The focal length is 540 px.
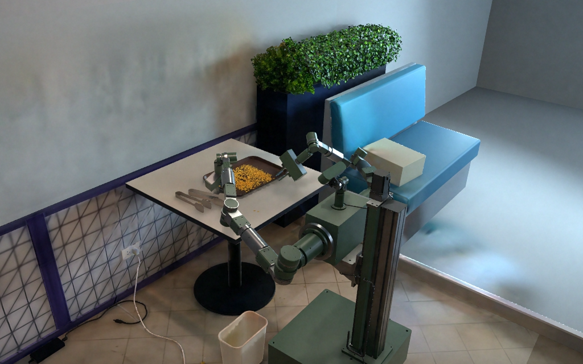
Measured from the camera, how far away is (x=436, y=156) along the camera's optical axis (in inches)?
147.48

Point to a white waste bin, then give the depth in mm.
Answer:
(246, 327), 2741 mm

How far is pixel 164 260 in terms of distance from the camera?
3.304m

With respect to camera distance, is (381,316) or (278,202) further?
(278,202)

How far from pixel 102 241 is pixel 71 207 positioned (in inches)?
11.84

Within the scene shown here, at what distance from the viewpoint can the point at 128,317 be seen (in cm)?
299.4

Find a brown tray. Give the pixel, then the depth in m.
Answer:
(274,168), 3.023 m

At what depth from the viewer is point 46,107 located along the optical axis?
2.404m

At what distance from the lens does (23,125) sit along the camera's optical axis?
2.345 meters

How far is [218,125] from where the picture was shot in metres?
3.293

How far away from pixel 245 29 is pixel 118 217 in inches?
52.22

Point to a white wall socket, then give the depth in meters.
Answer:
[135, 248], 3.053 meters

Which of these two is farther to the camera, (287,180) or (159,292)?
(159,292)

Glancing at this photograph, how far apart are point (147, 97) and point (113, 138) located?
27.8cm

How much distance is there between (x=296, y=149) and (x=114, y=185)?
3.921 feet

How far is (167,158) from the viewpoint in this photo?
120.34 inches

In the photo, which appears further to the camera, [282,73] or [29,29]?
[282,73]

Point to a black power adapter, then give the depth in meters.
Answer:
(37,357), 2.686 meters

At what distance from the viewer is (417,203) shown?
336.4 cm

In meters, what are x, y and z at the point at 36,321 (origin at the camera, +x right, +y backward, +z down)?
(-1.297, -2.720, 0.707)

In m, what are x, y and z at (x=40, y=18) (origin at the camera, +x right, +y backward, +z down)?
(-1.057, -2.252, -0.688)
